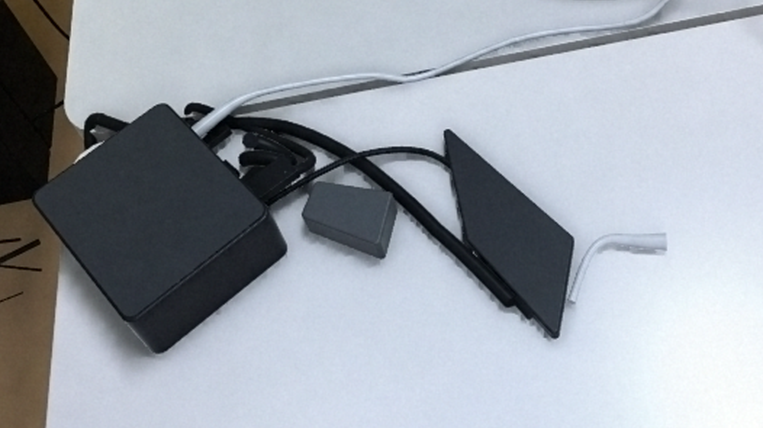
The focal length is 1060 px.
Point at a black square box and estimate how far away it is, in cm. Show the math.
Position in the image: (199, 219)
Opposite edges: (120, 130), (243, 288)
Size in the image = sqrt((243 - 120)^2 + (288 - 130)^2) = 200 px
Real size: about 13.4 cm
Depth = focal length * real size / size in the image = 1060 * 13.4 / 200 = 71.0 cm
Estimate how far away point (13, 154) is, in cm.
155.7
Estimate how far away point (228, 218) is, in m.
0.64
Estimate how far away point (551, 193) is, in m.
0.68
